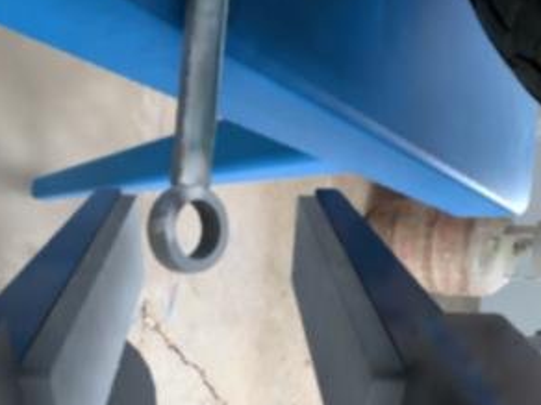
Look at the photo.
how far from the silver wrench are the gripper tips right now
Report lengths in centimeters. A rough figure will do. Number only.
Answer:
6
